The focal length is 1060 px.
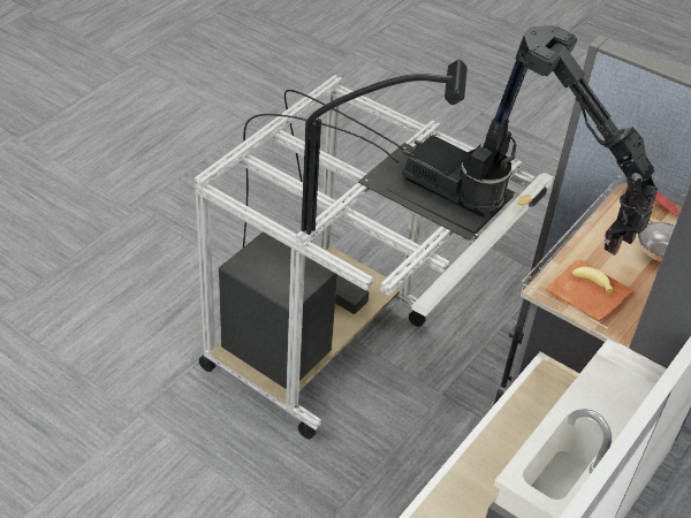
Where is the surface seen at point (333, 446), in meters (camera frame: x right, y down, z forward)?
(-0.027, 0.418, 2.366)

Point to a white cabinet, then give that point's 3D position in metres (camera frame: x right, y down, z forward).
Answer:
[422, 495], at (0.123, 0.383, 1.727)

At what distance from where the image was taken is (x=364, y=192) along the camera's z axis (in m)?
2.09

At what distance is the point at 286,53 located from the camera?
346.0cm

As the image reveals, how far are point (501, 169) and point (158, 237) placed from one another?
114.4 centimetres

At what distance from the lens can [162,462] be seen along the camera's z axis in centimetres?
230.3

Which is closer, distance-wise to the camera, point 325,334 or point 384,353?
point 325,334

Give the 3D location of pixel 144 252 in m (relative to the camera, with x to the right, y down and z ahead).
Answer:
(-0.531, -0.017, 2.764)

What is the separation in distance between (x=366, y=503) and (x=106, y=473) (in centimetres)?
56.8

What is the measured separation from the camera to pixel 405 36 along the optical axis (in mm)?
3567

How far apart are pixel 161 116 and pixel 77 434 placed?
118.5 cm

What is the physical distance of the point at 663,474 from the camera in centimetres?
237.4

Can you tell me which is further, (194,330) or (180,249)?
(180,249)

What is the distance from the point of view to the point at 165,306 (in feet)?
8.63

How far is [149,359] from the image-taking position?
2506 mm

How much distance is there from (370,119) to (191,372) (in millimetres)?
1108

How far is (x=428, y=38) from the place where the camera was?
3.56 m

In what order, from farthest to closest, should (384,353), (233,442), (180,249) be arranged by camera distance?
(180,249)
(384,353)
(233,442)

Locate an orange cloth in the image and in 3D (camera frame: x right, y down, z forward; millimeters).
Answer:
(585, 296), at (420, 66, 1899)
